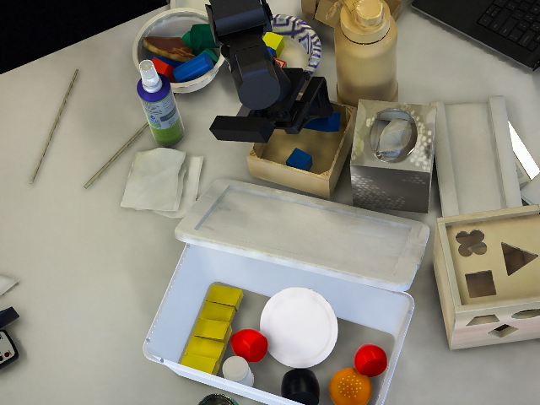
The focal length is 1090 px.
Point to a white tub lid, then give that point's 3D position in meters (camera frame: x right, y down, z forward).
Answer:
[293,240], at (0.032, 0.052, 1.522)

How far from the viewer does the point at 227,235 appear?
4.968 feet

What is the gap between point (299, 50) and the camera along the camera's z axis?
1777 millimetres

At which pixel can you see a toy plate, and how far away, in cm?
(305, 343), 152.4 cm

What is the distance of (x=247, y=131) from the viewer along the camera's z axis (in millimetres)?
1492

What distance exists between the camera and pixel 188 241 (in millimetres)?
1494

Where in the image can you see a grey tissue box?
[382,131]

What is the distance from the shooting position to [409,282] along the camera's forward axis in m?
1.439

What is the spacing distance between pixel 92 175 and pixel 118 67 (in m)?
0.205

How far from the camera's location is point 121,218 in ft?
5.480

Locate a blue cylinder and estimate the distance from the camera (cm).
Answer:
(188,72), 170.0 cm

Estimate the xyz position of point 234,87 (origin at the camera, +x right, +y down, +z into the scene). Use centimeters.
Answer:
(-5.8, -18.6, 176.0)

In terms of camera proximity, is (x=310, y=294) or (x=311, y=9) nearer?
(x=310, y=294)

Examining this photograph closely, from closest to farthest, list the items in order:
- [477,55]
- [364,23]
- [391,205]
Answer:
[364,23] → [391,205] → [477,55]

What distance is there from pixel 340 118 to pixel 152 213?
324mm

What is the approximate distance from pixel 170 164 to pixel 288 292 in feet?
0.992

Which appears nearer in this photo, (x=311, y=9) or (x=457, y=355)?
(x=457, y=355)

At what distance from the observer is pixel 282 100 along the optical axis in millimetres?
1547

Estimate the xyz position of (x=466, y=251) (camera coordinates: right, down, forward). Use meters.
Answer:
(0.279, 0.070, 1.551)

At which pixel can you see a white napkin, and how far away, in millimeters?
(172, 180), 1681 millimeters

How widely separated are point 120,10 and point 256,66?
145.6 centimetres

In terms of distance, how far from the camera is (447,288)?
144.5 centimetres
